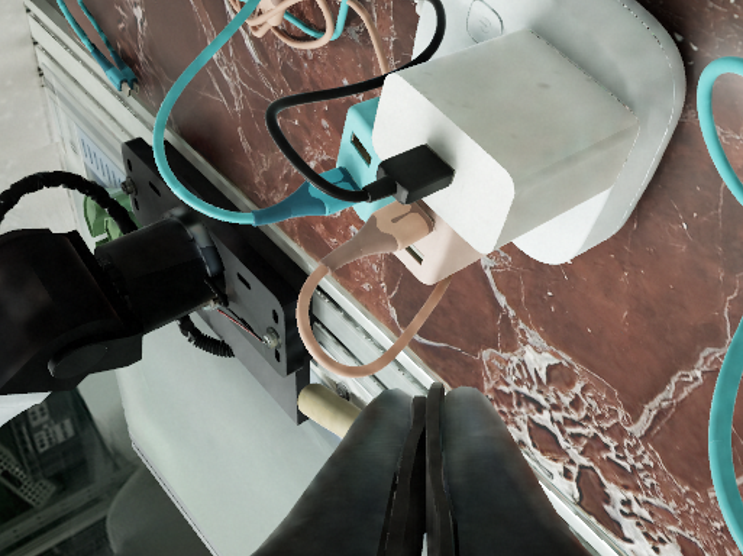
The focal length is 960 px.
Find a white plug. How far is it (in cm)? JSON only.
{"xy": [491, 164], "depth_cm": 25.3}
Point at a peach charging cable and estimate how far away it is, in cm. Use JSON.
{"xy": [303, 303], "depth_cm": 27.7}
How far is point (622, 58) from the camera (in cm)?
28.2
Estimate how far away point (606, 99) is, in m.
0.283
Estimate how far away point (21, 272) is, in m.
0.538
